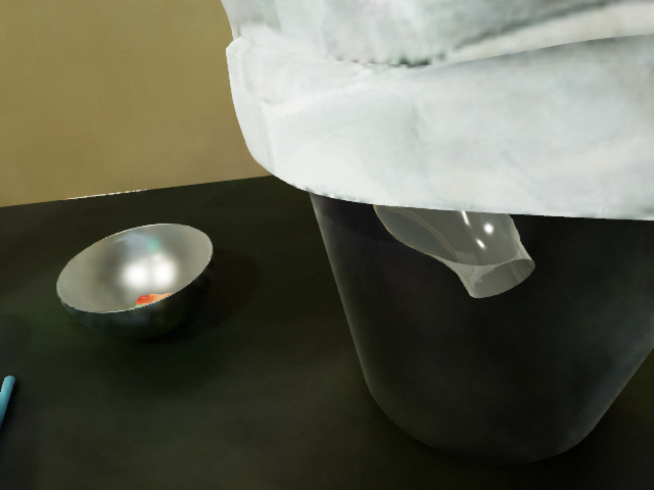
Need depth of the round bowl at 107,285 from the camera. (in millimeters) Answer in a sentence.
The camera sees the round bowl at 107,285 at a depth of 426 mm.

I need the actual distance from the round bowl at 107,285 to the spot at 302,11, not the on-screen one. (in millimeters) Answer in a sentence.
Measured in 3D, the distance from the round bowl at 107,285 to the spot at 302,11 is 358 mm.

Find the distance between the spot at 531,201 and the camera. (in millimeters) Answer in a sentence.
The estimated depth of the spot at 531,201 from the camera is 131 mm.

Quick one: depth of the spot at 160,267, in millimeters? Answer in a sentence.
Looking through the camera, the spot at 160,267 is about 447 mm away.

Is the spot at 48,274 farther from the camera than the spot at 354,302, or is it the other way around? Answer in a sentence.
Ranking the spot at 48,274 and the spot at 354,302 by depth, the farther comes out as the spot at 48,274.

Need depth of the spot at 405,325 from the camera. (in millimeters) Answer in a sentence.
From the look of it, the spot at 405,325 is 227 mm from the camera.

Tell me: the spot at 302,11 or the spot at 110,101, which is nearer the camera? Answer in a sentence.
For the spot at 302,11 versus the spot at 110,101, closer to the camera is the spot at 302,11.

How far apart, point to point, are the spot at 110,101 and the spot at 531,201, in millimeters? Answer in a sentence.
A straight line from the spot at 110,101 to the spot at 531,201 would be 578 mm long.

